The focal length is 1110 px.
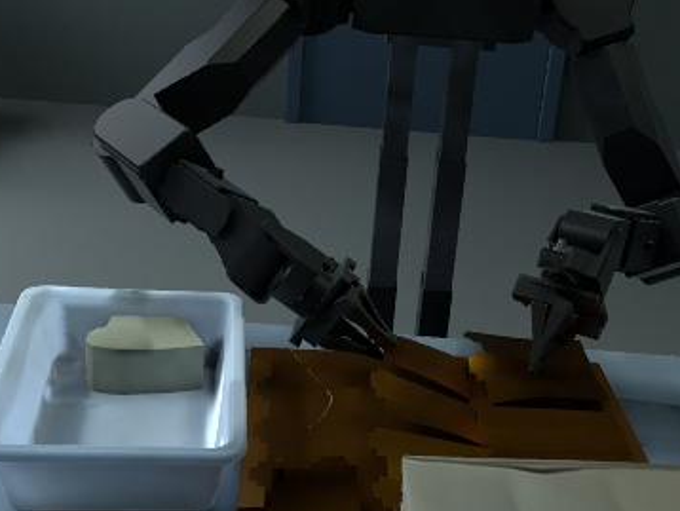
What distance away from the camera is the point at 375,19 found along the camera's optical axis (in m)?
1.57

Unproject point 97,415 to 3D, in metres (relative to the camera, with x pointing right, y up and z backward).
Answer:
(-0.255, -0.168, -1.161)

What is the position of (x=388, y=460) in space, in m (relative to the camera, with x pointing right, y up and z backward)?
(0.047, -0.199, -1.070)

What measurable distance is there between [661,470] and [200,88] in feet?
2.76

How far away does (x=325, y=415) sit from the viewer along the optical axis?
3.877 feet

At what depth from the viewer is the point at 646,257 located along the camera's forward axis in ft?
4.70

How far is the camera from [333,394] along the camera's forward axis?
1.22m

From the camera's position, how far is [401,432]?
1.12m

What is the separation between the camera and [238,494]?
1041 mm

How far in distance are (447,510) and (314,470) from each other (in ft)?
0.91

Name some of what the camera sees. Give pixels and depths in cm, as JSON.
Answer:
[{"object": "jagged orange-brown scrap", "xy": [245, 496], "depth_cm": 102.9}, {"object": "white plastic tray", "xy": [18, 424], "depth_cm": 107.6}]

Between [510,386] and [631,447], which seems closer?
[631,447]

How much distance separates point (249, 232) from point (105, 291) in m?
0.18

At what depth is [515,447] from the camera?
114.5cm

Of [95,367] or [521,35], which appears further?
[521,35]

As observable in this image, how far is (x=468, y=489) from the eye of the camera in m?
0.85

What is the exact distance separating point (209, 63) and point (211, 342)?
408mm
